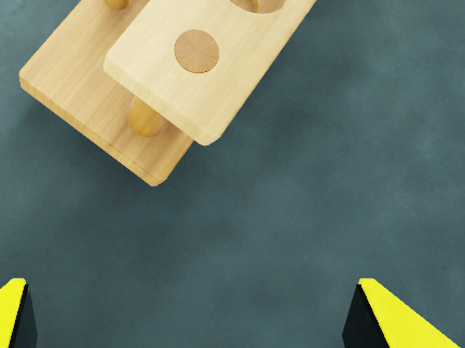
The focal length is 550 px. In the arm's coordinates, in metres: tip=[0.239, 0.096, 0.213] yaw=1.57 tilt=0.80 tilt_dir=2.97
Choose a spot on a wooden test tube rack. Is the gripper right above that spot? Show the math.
Wooden test tube rack: at (185, 51)
Going straight down, the gripper lands at: (123, 285)
Error right in the image ~ -0.001 m
Error up in the image ~ 0.063 m
Image right, in the arm's axes = (cos(yaw), sin(yaw)) = (cos(1.57), sin(1.57)) = (0.001, 1.000)
Image up, in the arm's axes = (-sin(yaw), cos(yaw)) = (-1.000, 0.001)
Move = error right * image right + error up * image up = -0.001 * (0.001, 1.000) + 0.063 * (-1.000, 0.001) = (-0.063, -0.001) m
Target = tip + move = (0.239, 0.096) + (-0.063, -0.001) = (0.176, 0.095) m
Distance to move = sqrt((-0.063)**2 + (-0.001)**2) = 0.063 m
Lined up (within 0.02 m)? 0.063 >= 0.02, so no
